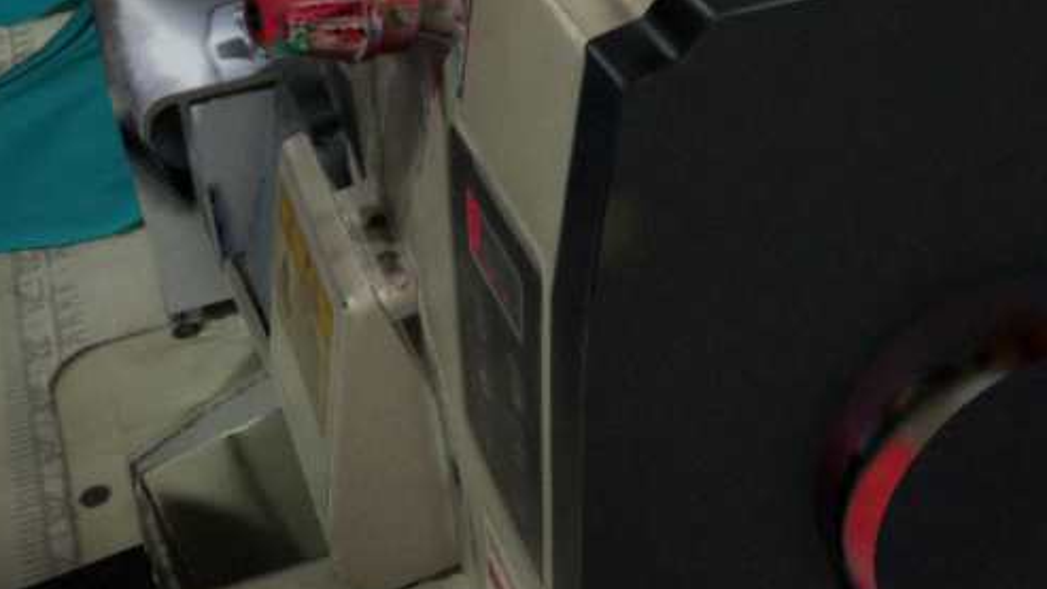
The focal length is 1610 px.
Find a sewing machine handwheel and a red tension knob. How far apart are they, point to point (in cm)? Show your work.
Sewing machine handwheel: at (1020, 477), depth ≈ 30.1 cm
Red tension knob: at (306, 15), depth ≈ 29.5 cm
Offset across the image ≈ 15.7 cm
Depth offset = 30.1 - 29.5 = 0.6 cm
Total distance = √(offset across the image² + depth offset²) = √(15.7² + 0.6²) = 15.7 cm
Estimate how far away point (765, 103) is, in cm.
25.1
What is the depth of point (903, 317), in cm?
29.0
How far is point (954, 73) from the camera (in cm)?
26.5
